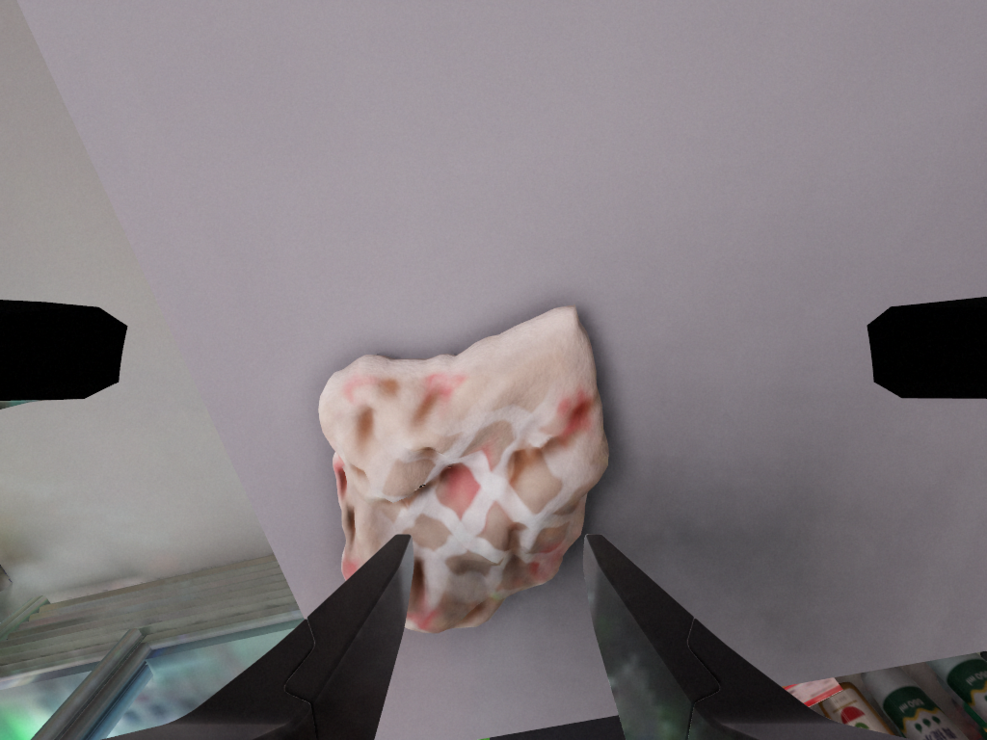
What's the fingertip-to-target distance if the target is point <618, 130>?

About 120 mm.

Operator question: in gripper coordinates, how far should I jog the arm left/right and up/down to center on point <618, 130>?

Right 34 mm; up 107 mm.

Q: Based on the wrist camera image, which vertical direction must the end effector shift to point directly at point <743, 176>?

Up.

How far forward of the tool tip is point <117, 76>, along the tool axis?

About 42 mm.

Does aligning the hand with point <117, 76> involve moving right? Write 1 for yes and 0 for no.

0

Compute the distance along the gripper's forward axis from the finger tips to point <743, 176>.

About 44 mm.

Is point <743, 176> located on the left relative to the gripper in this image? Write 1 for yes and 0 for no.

0

